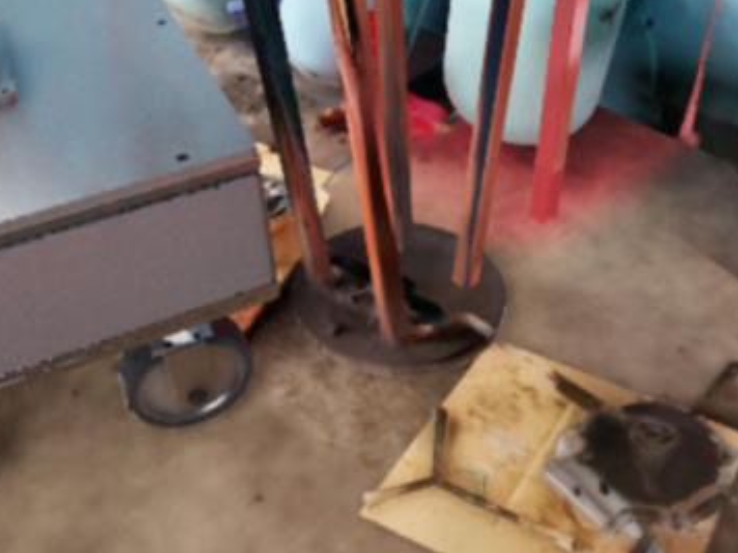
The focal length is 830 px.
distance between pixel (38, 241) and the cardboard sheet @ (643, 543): 0.64m
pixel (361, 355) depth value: 1.02m
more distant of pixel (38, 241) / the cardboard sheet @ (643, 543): the cardboard sheet @ (643, 543)
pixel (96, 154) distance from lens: 0.67m
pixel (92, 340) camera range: 0.72m
